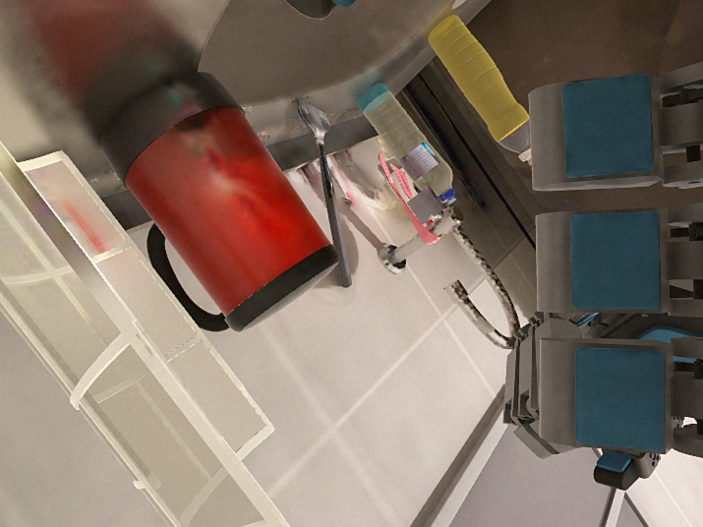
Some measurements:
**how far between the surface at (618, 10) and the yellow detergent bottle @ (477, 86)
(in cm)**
The surface at (618, 10) and the yellow detergent bottle @ (477, 86) sit about 25.4 centimeters from each other.

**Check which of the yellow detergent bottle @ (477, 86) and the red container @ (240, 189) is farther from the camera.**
Of the yellow detergent bottle @ (477, 86) and the red container @ (240, 189), the more remote from the camera is the yellow detergent bottle.

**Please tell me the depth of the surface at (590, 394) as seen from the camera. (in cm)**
From the lens, the surface at (590, 394) is about 12.7 centimeters away.

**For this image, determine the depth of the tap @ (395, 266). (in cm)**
The distance between the lens and the tap @ (395, 266) is 89.8 centimeters.

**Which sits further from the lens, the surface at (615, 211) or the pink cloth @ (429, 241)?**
Of the pair the pink cloth @ (429, 241) and the surface at (615, 211), the one farther out is the pink cloth @ (429, 241).

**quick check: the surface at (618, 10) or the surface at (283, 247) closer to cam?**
Weighing the surface at (618, 10) against the surface at (283, 247) for camera distance, the nearer is the surface at (283, 247).

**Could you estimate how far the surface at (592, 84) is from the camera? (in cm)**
From where the picture was taken, the surface at (592, 84) is about 12.9 centimeters away.

